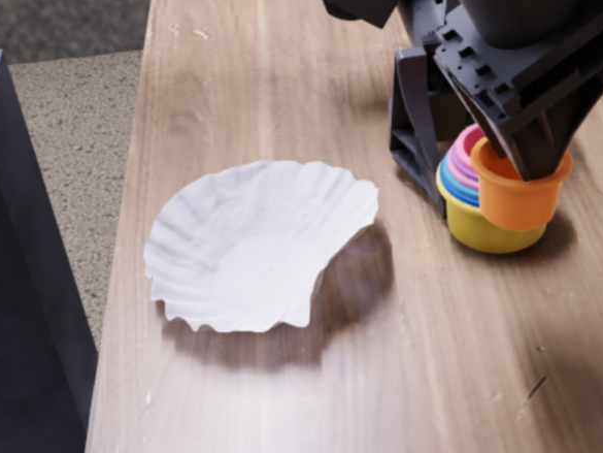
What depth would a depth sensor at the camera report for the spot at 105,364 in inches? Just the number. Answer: 27.3
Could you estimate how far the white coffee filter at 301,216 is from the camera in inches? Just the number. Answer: 30.5
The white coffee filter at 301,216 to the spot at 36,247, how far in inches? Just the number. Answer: 15.4
